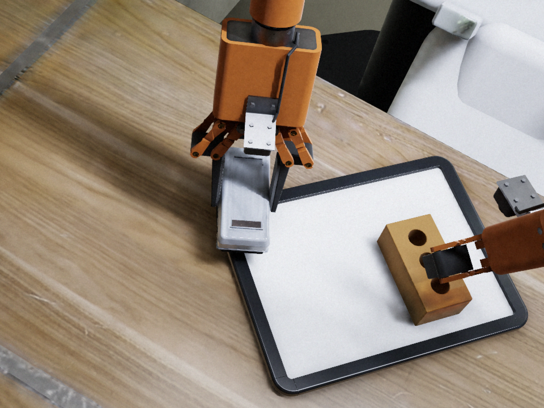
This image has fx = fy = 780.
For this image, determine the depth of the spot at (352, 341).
775 millimetres
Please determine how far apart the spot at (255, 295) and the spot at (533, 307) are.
297 millimetres
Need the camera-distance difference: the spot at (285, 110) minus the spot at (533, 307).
-142 millimetres
